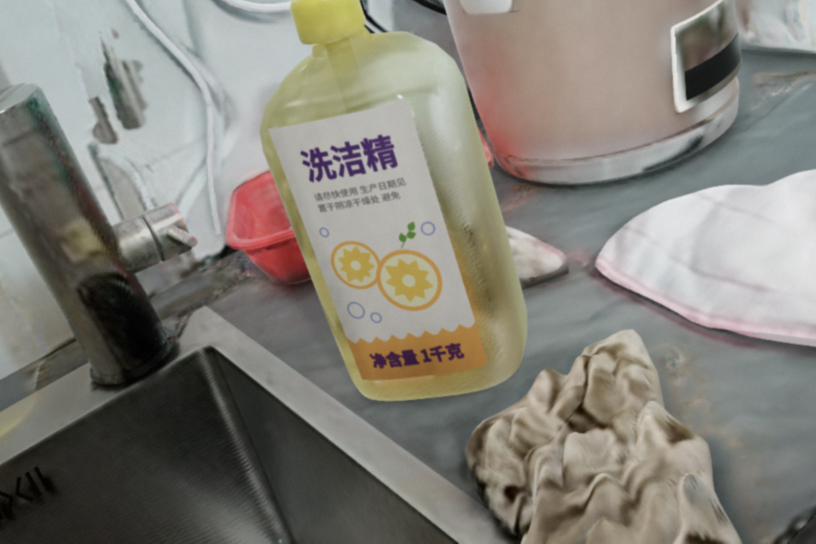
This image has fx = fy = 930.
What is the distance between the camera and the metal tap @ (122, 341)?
25.2 in or so.

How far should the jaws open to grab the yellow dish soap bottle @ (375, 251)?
Somewhere near 4.4 in.

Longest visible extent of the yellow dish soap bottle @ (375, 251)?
That's around 8.2 in.

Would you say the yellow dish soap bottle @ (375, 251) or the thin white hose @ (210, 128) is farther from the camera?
That would be the thin white hose.

